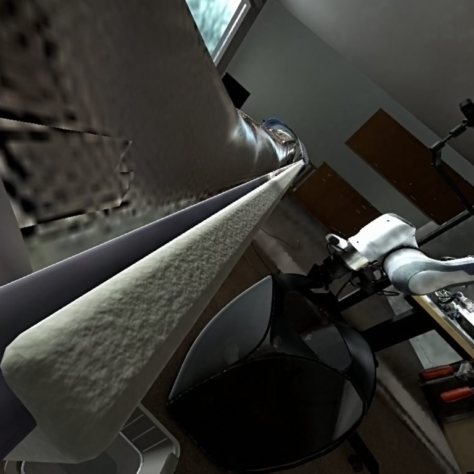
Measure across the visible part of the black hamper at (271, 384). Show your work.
True size ~ 61.6 cm
Endpoints: (201, 448), (343, 321)
Size in pixels = sqrt((343 - 201)**2 + (448 - 321)**2) = 191 px
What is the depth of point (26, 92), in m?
0.072
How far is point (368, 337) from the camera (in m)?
0.965
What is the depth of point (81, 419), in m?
0.035
